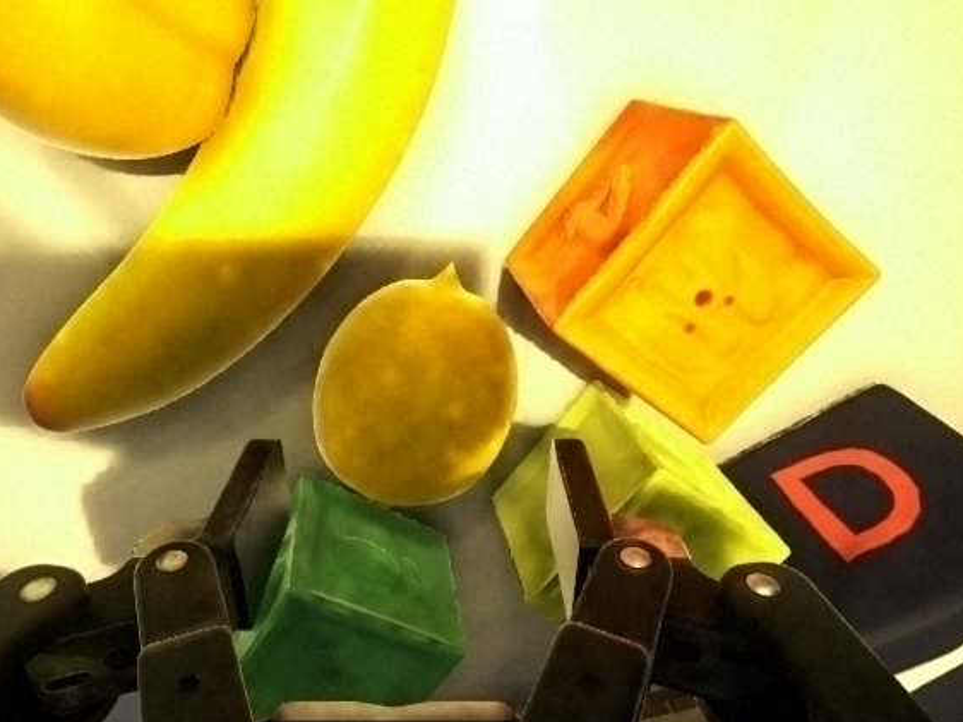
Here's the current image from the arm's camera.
How much is the width of the yellow lemon at 444,348?
[A] 2.2 inches [B] 0.7 inches [C] 3.8 inches [D] 1.2 inches

A

The orange cube at 711,300 — how long is it?
[A] 6.0 inches [B] 1.4 inches [C] 2.9 inches

C

